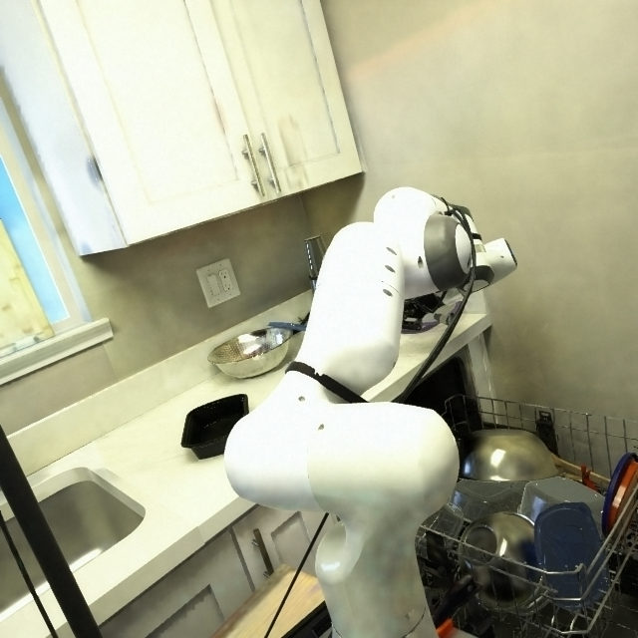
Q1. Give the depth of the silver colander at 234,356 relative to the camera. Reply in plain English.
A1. The range from the camera to the silver colander at 234,356 is 1.66 m.

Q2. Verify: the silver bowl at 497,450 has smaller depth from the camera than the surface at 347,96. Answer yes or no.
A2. Yes.

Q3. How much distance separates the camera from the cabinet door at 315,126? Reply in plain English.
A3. Seen from the camera, the cabinet door at 315,126 lies at a depth of 1.50 m.

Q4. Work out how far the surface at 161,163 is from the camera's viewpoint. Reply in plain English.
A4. In camera coordinates, the surface at 161,163 has a depth of 1.19 m.

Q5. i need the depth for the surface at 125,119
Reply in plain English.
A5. The z-distance from the camera to the surface at 125,119 is 1.14 m.

